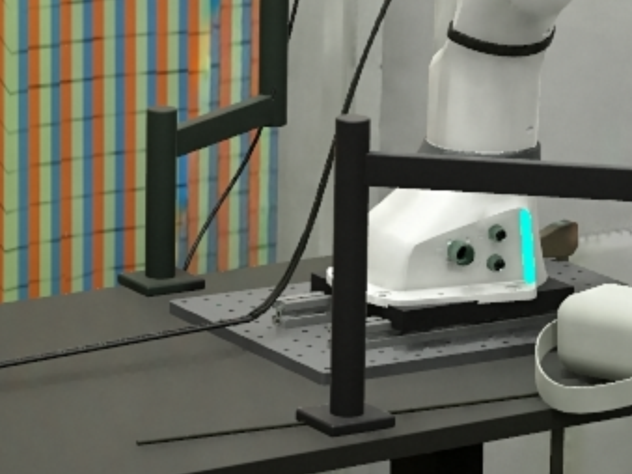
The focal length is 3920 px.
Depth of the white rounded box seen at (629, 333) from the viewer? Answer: roughly 370 cm
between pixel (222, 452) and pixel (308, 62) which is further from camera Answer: pixel (308, 62)
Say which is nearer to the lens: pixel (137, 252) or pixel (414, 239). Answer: pixel (414, 239)
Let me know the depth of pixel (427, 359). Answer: roughly 378 cm
